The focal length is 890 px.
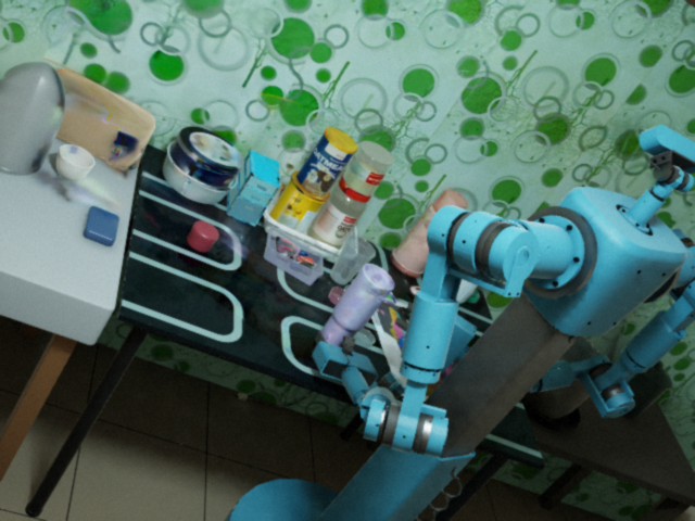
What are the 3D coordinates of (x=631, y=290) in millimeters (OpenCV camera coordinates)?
(556, 58, 1749)

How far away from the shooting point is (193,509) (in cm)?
263.9

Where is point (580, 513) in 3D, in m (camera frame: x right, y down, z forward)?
(0.969, 1.054, 3.713)

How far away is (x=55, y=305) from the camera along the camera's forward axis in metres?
1.93

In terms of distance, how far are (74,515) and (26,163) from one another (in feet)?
3.14

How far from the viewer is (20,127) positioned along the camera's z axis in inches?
82.69

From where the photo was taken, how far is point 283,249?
7.939 ft

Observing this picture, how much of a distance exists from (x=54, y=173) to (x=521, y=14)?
1.30 meters

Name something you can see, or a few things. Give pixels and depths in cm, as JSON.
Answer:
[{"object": "clear jar", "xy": [368, 173], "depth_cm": 246.1}, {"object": "lavender flask", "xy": [366, 304], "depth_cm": 212.3}, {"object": "round container", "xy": [190, 180], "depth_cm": 238.2}]

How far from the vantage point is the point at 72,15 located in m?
2.30

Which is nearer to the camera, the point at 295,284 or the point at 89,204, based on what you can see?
the point at 89,204

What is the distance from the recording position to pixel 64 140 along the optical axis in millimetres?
2343

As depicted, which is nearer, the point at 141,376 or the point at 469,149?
the point at 469,149

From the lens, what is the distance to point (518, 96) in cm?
257.3

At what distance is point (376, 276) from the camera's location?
211.5 cm

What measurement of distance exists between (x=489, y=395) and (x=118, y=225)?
0.99 metres

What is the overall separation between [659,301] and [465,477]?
1.01m

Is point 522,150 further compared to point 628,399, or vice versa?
point 522,150
